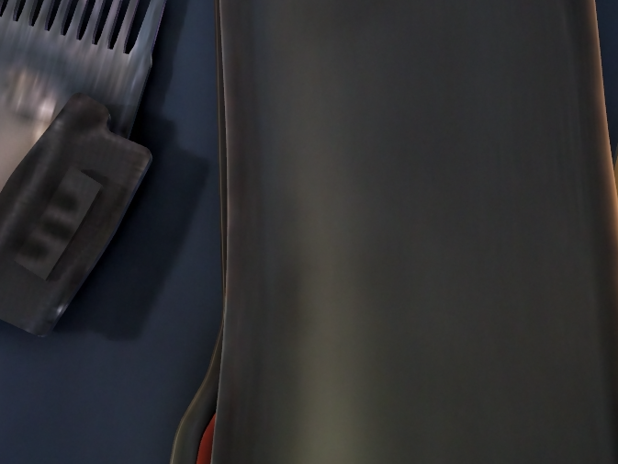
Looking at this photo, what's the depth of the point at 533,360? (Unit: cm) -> About 9.5 cm.
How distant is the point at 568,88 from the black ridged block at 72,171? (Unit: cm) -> About 5.8 cm.
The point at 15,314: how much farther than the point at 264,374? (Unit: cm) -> About 3.5 cm.
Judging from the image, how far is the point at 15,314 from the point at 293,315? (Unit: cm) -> About 4.7 cm.
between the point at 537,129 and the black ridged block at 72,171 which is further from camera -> The black ridged block at 72,171.
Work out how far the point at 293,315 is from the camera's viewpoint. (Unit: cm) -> About 9.8 cm.
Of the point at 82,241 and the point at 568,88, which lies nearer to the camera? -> The point at 568,88.
